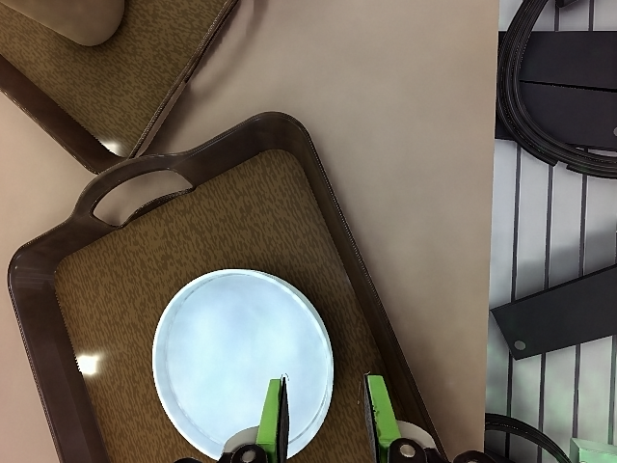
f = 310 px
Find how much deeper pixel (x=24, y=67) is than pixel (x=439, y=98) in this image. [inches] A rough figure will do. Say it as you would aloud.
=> Three inches.
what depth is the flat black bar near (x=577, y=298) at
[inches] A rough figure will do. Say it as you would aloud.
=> Twelve inches.
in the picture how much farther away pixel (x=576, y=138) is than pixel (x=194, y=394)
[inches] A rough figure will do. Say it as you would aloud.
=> Four inches.
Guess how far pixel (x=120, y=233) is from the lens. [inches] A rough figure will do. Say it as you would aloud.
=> Eleven inches.
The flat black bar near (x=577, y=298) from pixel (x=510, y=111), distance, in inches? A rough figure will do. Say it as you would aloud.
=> Eight inches.
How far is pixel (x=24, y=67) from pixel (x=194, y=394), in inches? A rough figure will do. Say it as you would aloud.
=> Thirteen inches.
